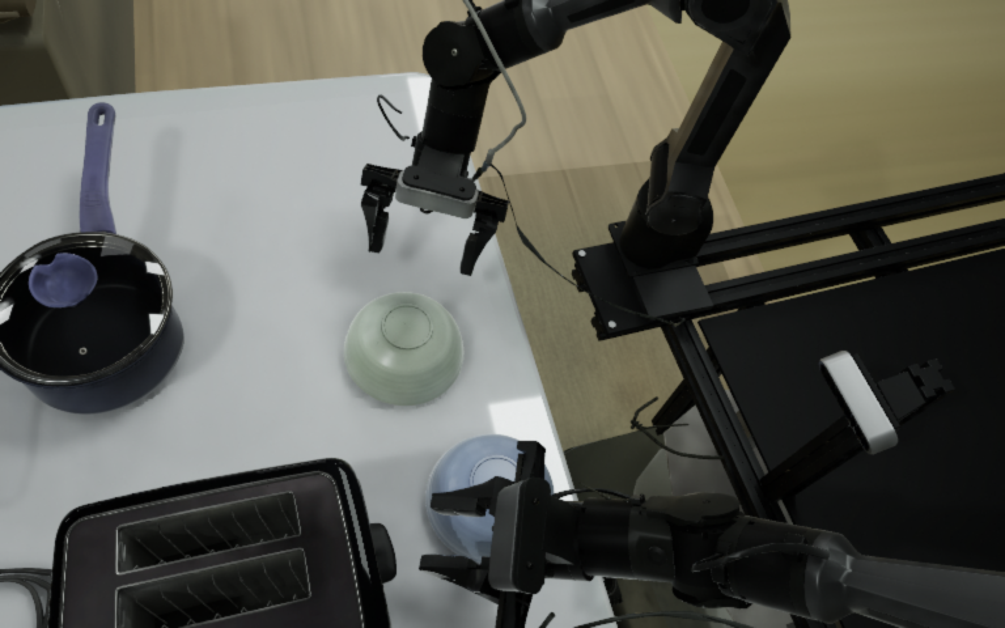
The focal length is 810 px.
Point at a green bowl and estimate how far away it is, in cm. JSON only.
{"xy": [418, 366], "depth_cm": 83.5}
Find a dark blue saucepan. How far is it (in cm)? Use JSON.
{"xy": [126, 386], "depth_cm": 78.6}
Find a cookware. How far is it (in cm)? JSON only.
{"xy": [52, 322], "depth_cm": 74.6}
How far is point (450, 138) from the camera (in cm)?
79.0
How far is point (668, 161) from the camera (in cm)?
87.4
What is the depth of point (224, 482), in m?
0.633
